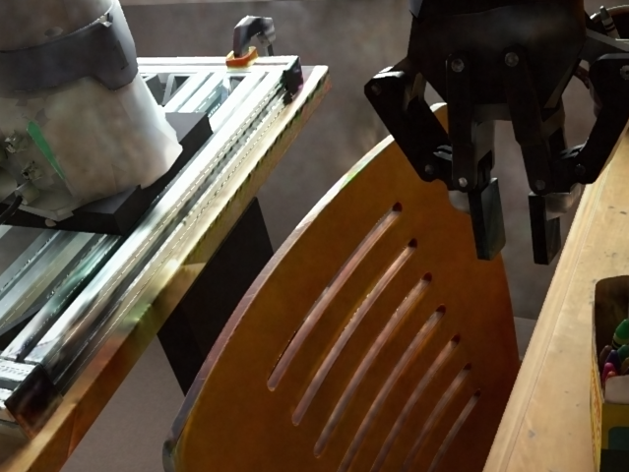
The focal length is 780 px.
Question: If I'm looking through this camera, how far away is pixel (220, 13)? (in mm) Answer in JSON.
Answer: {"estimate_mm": 1302}

Question: How far from the camera would you say pixel (372, 32) is? (in mm) Answer in JSON.
Answer: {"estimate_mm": 1202}

Question: Find the depth of pixel (402, 32). (in mm) Answer in JSON.
Answer: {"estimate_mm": 1180}

Question: What is the true 3D distance from pixel (402, 32) to pixel (220, 13)? (in mm) Answer in JSON.
Answer: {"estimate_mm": 315}

Question: How far back from the lens is pixel (269, 399)? (in mm) Answer in JSON.
Answer: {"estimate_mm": 547}

